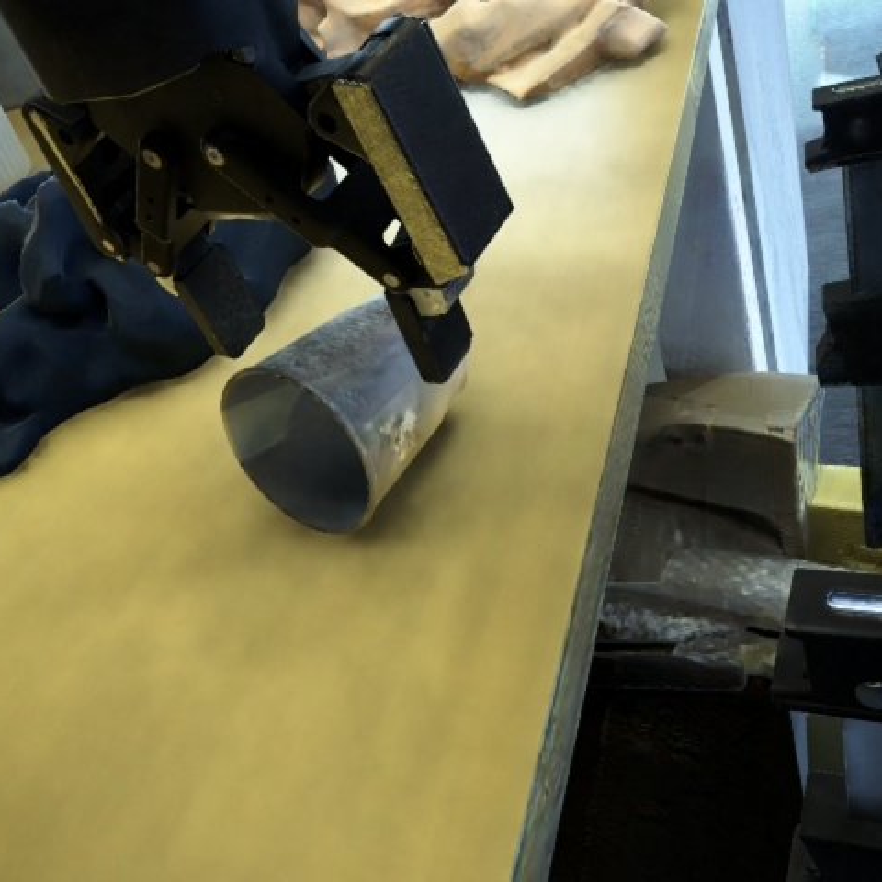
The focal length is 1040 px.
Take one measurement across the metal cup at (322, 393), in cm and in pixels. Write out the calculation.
Real size ≈ 5.7 cm
Opposite edges: (271, 354), (409, 461)
Apparent size = √((409 - 271)² + (461 - 354)²) = 175 px
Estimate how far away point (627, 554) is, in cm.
87.8
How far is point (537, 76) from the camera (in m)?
0.595
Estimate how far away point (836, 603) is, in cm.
21.3
